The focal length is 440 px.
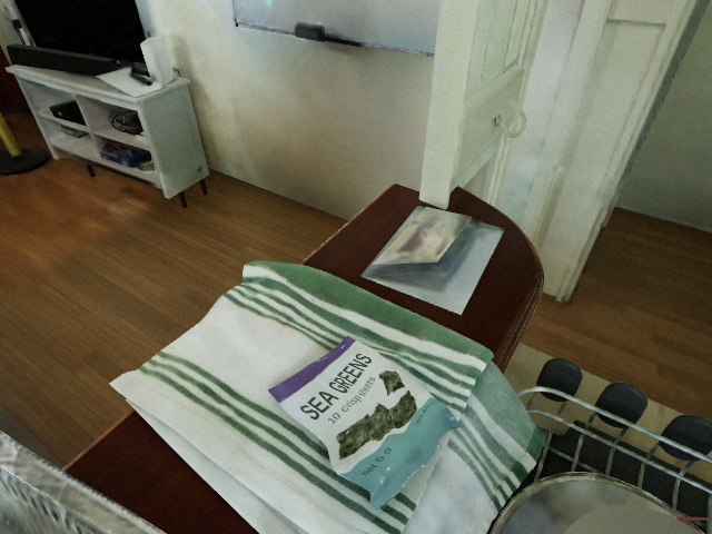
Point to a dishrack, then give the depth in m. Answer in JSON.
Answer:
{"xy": [633, 403], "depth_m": 0.433}

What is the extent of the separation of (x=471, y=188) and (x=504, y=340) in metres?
0.398

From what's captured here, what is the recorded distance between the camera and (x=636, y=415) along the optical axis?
1.434 feet

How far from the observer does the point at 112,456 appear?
364 mm

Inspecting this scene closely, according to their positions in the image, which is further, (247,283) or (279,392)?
(247,283)

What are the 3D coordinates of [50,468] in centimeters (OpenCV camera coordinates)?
(-19.6, 13.0, 28.3)

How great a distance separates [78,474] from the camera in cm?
35.3

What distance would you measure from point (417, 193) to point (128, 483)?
513 millimetres

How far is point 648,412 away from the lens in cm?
57.0

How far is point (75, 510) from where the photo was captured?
270 millimetres

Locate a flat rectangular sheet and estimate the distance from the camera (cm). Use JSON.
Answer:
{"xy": [436, 260], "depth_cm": 54.9}

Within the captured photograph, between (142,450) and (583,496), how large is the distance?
1.264ft

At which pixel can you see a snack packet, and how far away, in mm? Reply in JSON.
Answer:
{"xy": [388, 442], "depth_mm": 313}

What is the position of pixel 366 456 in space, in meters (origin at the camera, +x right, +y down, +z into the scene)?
(0.007, 0.133, 0.308)

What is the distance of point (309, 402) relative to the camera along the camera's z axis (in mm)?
366

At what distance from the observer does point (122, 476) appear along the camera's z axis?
35.2 centimetres

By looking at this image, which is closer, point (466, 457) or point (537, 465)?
point (466, 457)

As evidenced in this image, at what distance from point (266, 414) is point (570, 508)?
0.275 m

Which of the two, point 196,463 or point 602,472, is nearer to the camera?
point 196,463

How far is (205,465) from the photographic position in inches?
13.92
